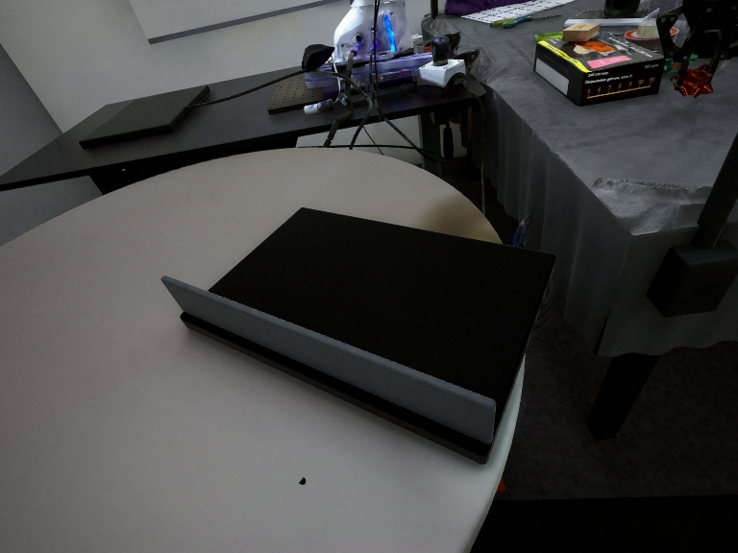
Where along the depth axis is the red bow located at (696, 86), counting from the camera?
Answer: Around 21.9 inches.
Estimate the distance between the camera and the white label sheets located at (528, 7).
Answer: Around 52.9 inches.
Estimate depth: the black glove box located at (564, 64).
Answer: Around 28.1 inches.
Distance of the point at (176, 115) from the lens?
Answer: Around 39.4 inches.
